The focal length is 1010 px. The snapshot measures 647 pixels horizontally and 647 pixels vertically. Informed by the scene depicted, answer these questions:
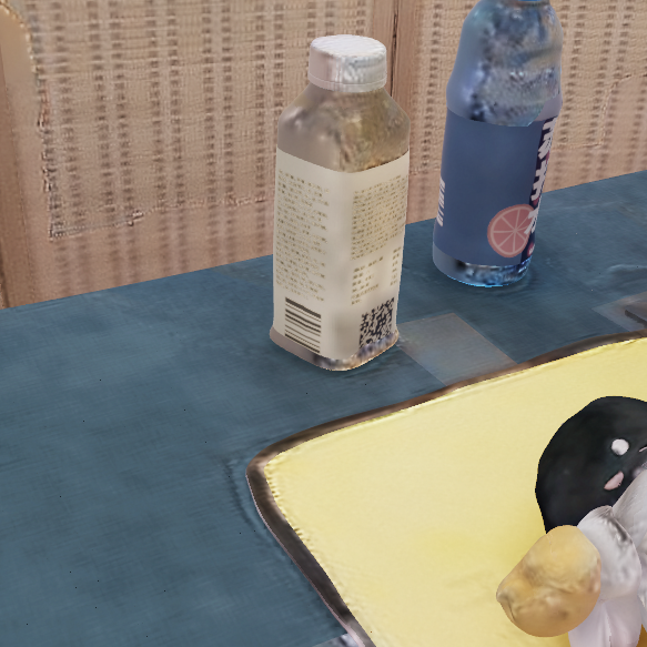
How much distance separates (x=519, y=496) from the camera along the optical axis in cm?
47.5

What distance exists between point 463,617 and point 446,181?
0.997 ft

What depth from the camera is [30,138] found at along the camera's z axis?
1.155 metres

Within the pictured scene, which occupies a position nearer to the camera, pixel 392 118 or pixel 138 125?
pixel 392 118

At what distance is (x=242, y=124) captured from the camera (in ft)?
4.028

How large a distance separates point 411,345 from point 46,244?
29.65 inches

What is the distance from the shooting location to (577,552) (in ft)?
1.164

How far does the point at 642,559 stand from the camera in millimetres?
384

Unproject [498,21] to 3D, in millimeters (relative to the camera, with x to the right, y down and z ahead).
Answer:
(101, -174, 571)

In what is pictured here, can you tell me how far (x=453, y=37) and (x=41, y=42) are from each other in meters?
0.494

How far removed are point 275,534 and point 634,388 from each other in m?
0.228

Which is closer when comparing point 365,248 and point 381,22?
point 365,248

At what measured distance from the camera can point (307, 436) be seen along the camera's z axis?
508mm

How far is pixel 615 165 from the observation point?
1373 millimetres

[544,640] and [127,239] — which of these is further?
[127,239]

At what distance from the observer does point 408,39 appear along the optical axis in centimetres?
123.7

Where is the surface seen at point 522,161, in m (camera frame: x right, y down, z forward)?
(0.120, -0.098, 0.604)
